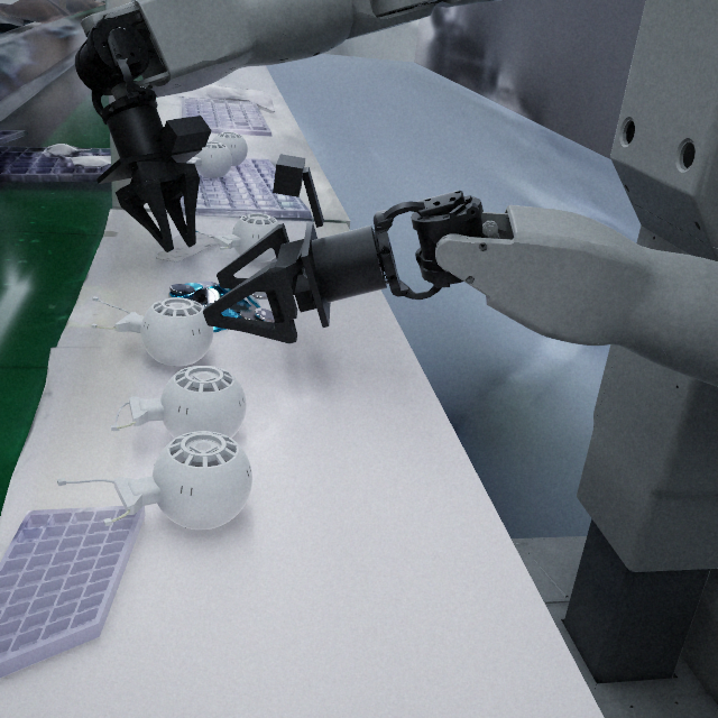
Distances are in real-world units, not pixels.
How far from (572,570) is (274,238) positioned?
83.1cm

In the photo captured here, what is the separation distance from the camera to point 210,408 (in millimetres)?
597

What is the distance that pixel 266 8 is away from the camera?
37.95 inches

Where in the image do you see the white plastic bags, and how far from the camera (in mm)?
(210,91), 2202 mm

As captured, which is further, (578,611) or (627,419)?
(578,611)

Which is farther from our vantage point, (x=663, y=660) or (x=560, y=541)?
(x=560, y=541)

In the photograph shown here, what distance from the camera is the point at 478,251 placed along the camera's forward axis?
0.67m

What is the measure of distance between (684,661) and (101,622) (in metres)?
0.97

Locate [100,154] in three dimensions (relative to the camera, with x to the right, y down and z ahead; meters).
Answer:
(-0.464, -0.367, 1.465)

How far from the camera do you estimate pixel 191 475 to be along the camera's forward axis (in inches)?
19.97

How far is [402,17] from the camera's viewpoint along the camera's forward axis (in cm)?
109.2

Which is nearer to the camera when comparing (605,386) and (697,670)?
(605,386)

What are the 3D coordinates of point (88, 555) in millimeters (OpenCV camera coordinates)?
(-165, 120, 496)

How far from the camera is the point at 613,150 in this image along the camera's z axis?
926 millimetres

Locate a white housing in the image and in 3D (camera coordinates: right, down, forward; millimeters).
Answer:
(199,487), at (-99, 80, 506)

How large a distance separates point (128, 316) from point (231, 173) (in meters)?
0.74

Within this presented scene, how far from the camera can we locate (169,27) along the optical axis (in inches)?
35.57

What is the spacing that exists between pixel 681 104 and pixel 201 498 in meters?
0.61

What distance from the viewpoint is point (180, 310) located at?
72.4 centimetres
